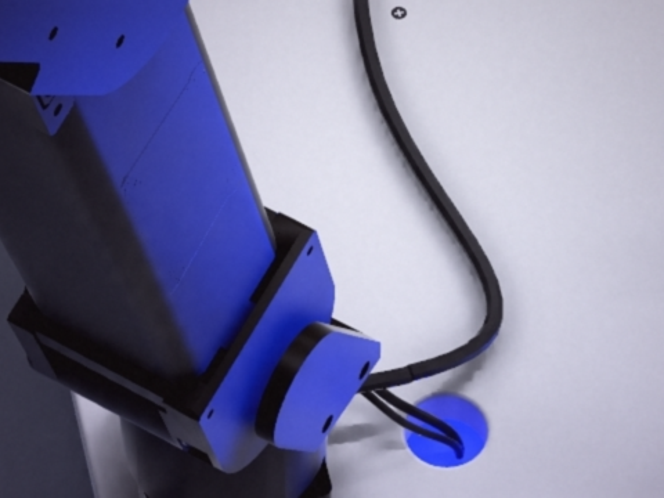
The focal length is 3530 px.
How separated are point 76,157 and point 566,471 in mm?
328

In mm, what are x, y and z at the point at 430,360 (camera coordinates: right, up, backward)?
(30, -33, -1058)

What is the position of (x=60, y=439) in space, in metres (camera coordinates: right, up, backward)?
(-0.149, -0.104, -1.935)

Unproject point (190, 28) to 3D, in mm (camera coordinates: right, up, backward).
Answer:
(-32, 49, -786)

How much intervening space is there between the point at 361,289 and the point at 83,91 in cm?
40.0

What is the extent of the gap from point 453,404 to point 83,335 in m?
0.193

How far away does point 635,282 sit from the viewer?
1095 mm

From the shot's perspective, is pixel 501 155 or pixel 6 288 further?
pixel 6 288

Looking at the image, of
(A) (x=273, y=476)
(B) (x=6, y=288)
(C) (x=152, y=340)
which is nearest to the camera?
(C) (x=152, y=340)

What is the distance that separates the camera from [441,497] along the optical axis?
41.47 inches

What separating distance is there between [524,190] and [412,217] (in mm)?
37

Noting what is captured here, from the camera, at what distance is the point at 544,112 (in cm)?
113.0

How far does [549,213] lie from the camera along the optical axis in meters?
1.109

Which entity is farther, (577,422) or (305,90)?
(305,90)

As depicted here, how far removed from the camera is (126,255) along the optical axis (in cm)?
82.4

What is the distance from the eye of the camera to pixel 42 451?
1.931 m

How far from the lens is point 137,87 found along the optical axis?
30.46 inches

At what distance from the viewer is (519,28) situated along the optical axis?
114.9cm

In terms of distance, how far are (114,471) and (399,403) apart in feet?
0.289

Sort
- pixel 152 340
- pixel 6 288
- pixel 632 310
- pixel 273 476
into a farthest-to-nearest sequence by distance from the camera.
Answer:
pixel 6 288, pixel 632 310, pixel 273 476, pixel 152 340

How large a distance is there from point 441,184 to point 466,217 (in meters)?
0.015

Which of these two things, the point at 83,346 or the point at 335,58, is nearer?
the point at 83,346

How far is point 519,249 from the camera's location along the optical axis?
3.614ft
